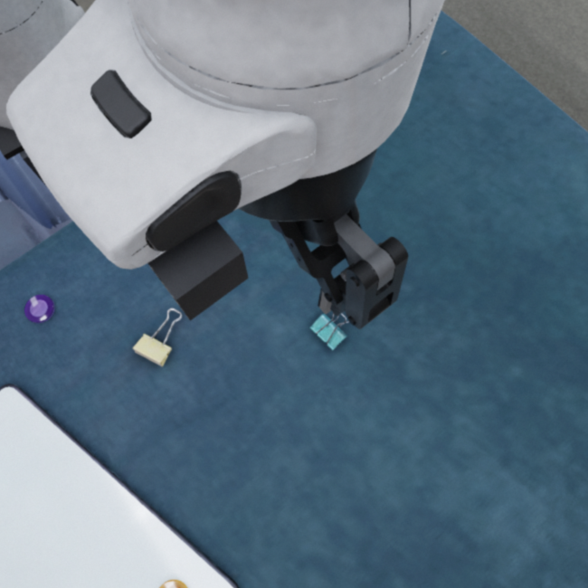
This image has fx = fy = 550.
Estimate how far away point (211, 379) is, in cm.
53.8
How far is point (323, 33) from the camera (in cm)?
12.0
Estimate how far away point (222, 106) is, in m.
0.142
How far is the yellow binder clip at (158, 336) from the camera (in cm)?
57.0
